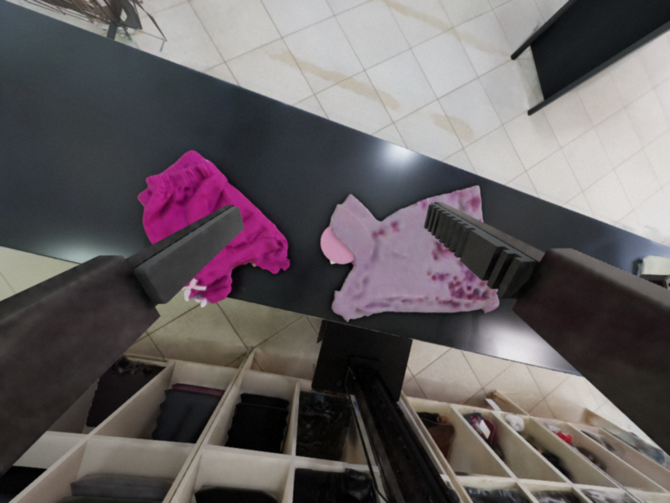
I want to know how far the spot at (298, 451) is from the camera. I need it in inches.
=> Looks like 37.8 in.
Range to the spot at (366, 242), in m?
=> Looks like 0.322 m.
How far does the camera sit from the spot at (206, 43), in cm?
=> Around 127.2 cm.
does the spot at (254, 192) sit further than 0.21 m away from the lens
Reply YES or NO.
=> YES
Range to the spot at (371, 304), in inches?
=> Roughly 12.8 in.
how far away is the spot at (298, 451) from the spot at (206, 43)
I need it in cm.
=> 245.6 cm
